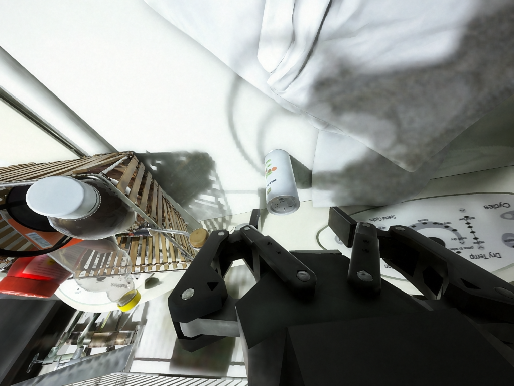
Input: Which is closer to your fingertips, pixel (231, 70) or pixel (123, 103)? Tell me briefly.
Output: The nearer one: pixel (231, 70).
Input: Would moving the gripper 20 cm in its pointing direction leave it still before pixel (290, 151)? (Y/N)
Output: N
Input: What vertical jog, in the gripper's own frame, puts the fingertips in line with pixel (290, 151)? Answer in centimeters. Tell me briefly.
Output: 6.0 cm up in the wrist view.
